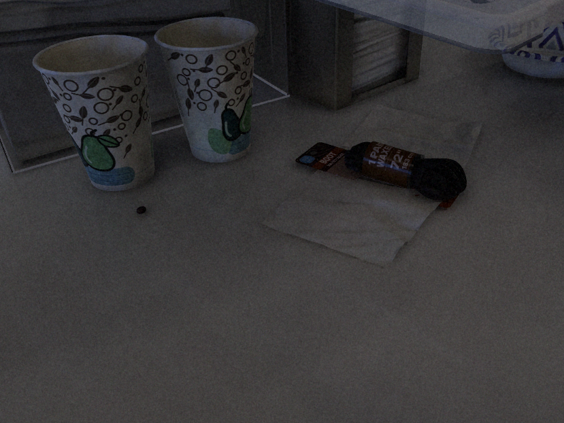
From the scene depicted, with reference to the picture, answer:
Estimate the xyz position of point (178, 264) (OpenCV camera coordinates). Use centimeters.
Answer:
(-7.5, 3.9, 39.5)

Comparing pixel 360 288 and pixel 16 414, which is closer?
pixel 16 414

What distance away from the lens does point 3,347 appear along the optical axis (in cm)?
33.9

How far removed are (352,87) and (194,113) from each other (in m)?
0.211

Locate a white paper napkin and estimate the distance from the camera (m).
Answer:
(374, 228), 0.414 m

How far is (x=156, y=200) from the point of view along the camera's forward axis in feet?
1.523

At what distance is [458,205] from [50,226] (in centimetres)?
33.2

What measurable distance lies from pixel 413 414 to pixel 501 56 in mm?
574

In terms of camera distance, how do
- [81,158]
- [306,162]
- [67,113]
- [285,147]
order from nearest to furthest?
[67,113] < [81,158] < [306,162] < [285,147]

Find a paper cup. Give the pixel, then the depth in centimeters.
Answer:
(95,98), 41.6 centimeters

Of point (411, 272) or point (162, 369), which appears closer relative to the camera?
point (162, 369)

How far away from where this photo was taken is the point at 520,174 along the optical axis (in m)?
0.475

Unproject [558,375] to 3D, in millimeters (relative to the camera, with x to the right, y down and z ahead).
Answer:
(157, 93, 303)

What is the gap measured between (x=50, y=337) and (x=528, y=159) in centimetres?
42.4

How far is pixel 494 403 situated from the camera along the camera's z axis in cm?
29.0

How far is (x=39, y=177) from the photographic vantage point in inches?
19.84

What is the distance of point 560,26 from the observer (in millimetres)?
703

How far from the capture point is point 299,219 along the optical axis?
0.428 m

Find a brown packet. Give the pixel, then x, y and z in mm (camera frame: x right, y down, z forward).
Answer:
(435, 173), at (123, -30, 431)

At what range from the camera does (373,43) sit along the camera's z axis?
0.597 m
